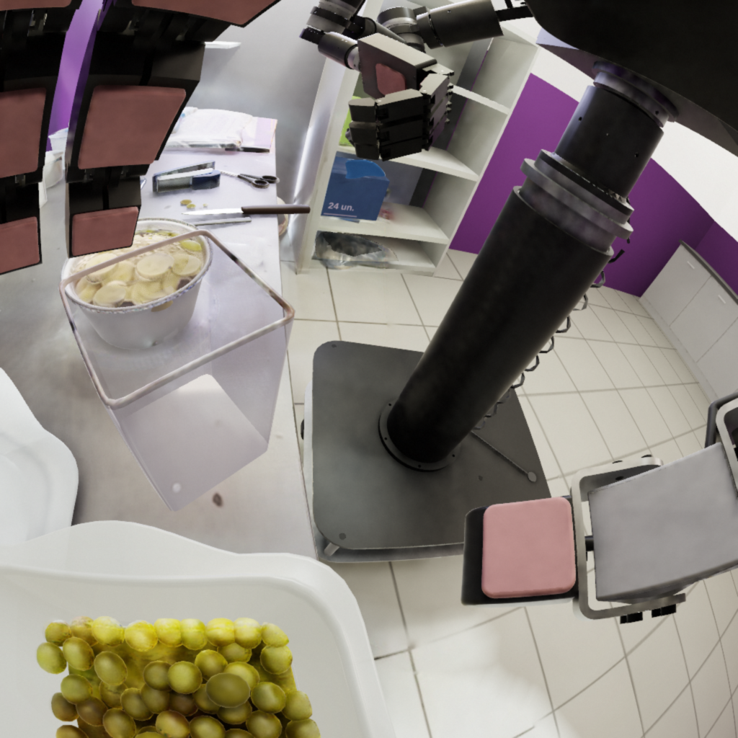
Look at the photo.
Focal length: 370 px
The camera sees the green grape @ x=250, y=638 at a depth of 15.2 cm.
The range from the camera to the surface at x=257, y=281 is 17.1 cm.
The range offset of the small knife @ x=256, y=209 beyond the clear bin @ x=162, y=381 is 33.1 cm.
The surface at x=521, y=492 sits 80.3 cm from the camera.
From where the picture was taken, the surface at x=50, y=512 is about 15.1 cm away.
